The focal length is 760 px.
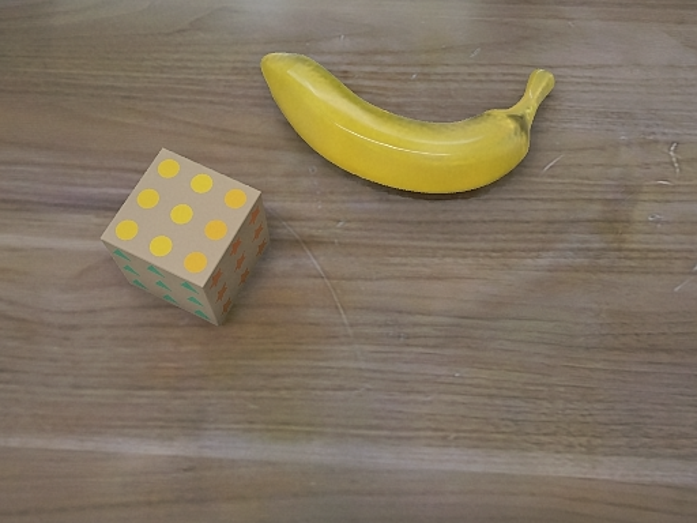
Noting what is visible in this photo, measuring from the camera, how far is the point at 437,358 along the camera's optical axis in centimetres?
39.1

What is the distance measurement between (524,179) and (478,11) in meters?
0.124

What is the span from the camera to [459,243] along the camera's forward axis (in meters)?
0.418

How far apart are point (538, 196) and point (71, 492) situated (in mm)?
290

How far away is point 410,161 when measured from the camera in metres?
0.403

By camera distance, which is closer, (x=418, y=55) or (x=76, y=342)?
(x=76, y=342)

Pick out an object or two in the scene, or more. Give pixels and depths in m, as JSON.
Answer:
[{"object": "patterned cube", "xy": [192, 244], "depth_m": 0.352}, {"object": "toy banana", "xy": [415, 162], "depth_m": 0.403}]

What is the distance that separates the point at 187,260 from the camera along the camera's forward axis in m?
0.349

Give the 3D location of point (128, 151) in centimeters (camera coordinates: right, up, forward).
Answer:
(-12.7, 6.3, 43.8)

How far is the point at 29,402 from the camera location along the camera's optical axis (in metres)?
0.378

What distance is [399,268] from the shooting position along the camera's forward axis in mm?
411

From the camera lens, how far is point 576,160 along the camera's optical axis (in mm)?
440

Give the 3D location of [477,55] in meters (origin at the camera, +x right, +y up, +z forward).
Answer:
(0.080, 0.128, 0.470)

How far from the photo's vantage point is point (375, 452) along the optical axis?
0.371m

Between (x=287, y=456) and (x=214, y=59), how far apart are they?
24.5 centimetres

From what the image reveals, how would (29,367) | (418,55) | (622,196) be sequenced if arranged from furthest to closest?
(418,55), (622,196), (29,367)

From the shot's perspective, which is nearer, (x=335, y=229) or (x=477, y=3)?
(x=335, y=229)

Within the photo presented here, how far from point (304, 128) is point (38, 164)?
0.507 feet
